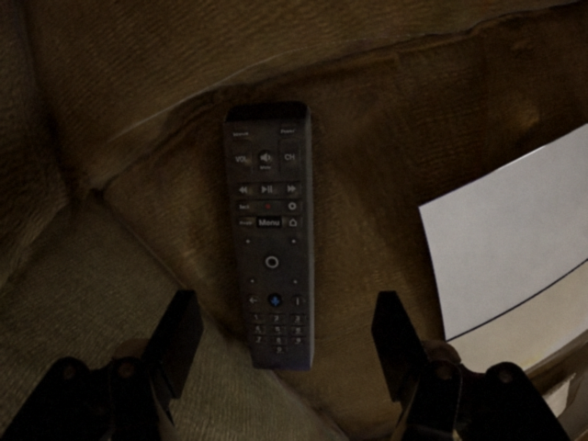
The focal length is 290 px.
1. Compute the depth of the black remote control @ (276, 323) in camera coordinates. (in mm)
177
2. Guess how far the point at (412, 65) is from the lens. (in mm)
144
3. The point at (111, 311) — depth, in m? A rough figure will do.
0.13
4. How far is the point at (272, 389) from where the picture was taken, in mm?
213
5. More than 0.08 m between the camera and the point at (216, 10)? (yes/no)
Yes.
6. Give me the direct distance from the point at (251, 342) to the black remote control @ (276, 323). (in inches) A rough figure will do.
1
